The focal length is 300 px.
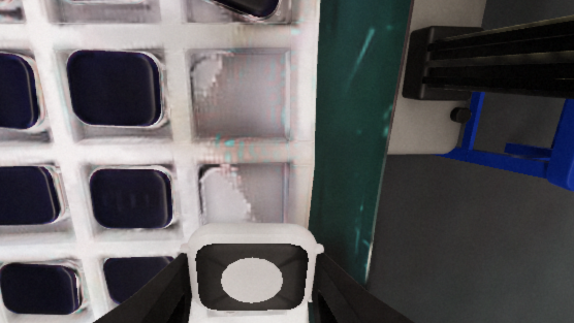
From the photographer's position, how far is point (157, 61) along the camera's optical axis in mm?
144

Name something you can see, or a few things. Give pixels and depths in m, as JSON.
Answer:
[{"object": "watch", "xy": [274, 267], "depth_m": 0.099}]

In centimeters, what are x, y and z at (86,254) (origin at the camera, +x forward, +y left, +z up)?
(16.6, 11.6, -5.4)

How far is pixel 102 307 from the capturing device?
0.581 ft

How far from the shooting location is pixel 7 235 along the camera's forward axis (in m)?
0.166

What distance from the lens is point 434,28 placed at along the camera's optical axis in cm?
66.7

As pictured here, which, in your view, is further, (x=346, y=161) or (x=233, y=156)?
(x=346, y=161)

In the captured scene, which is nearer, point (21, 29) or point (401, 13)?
point (21, 29)

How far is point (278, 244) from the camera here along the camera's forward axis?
9.7 centimetres

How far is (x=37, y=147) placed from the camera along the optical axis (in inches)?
5.76

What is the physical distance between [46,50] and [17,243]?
0.362 ft

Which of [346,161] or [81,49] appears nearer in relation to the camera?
[81,49]

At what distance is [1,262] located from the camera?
0.162 meters

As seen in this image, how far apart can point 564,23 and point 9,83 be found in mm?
557

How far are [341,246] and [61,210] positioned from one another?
19.5 cm

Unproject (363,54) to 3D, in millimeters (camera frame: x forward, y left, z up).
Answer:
(206, -51, 72)

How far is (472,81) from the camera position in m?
0.545

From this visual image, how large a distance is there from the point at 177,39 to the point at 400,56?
0.147 m
